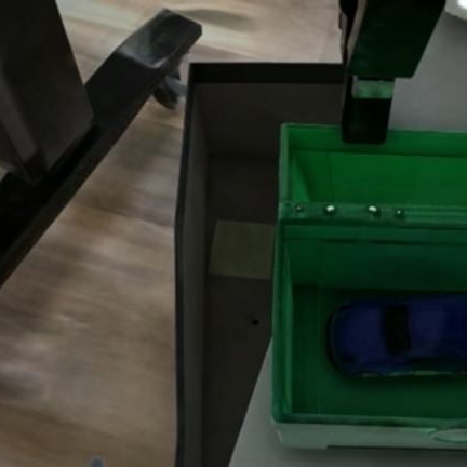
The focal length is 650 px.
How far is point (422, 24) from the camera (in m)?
0.229
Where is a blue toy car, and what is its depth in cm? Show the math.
Location: (421, 328)
Endpoints: (407, 297), (410, 376)
Apparent span = sqrt((410 - 407)**2 + (376 - 297)**2) = 79 px
Physical span ~ 3.3 cm
Depth = focal length * physical span / apparent span = 650 * 3.3 / 79 = 27.2 cm
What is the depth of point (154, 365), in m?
0.891
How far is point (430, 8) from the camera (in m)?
0.219
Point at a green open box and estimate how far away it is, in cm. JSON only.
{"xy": [449, 187], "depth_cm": 32.6}
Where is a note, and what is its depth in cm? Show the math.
Location: (247, 253)
Endpoints: (212, 246), (272, 252)
Apparent span = sqrt((272 - 212)**2 + (252 - 246)**2) = 60 px
Physical span ~ 4.9 cm
Depth = focal length * physical span / apparent span = 650 * 4.9 / 60 = 53.1 cm
